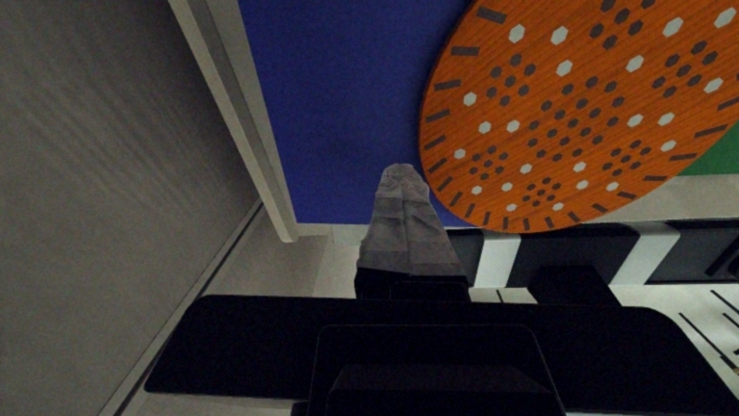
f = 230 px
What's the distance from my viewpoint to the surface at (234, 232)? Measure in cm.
About 31 centimetres.

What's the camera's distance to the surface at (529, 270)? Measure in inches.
About 18 inches.

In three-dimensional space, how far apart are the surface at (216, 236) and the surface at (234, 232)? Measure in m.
About 0.03 metres.

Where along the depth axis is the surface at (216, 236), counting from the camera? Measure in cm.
About 28 centimetres.

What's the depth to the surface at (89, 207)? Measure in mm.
About 166 millimetres.

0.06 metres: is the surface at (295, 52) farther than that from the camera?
Yes.

